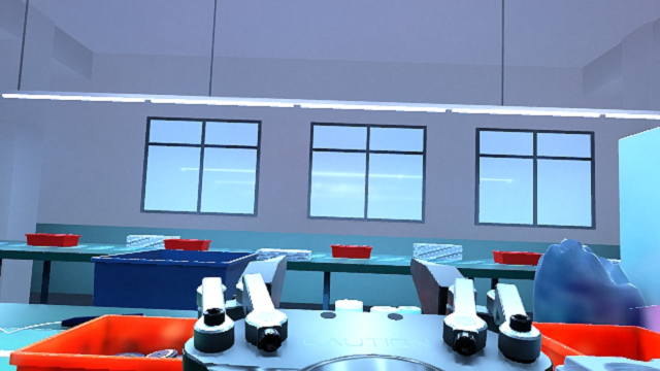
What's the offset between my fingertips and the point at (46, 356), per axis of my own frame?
left 12.0 inches / down 6.8 inches / forward 9.0 inches
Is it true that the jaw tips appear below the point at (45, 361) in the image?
no
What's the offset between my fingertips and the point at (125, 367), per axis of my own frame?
left 8.8 inches / down 7.2 inches / forward 8.9 inches
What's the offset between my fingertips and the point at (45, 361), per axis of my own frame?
left 12.1 inches / down 7.0 inches / forward 9.0 inches
